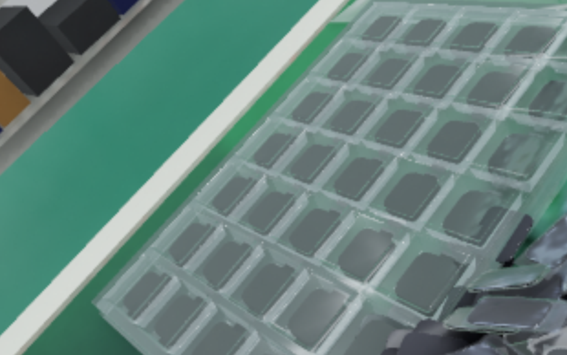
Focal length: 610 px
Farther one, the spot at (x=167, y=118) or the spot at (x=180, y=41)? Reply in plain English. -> The spot at (x=180, y=41), I'd say.
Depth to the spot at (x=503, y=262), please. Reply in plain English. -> Estimated at 0.389 m.
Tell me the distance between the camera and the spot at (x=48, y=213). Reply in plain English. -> Roughly 0.731 m.
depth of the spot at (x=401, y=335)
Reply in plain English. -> 0.373 m or so.
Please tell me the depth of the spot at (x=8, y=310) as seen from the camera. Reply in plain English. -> It's 0.631 m away.
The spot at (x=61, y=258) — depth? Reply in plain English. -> The spot at (x=61, y=258) sits about 0.651 m away.
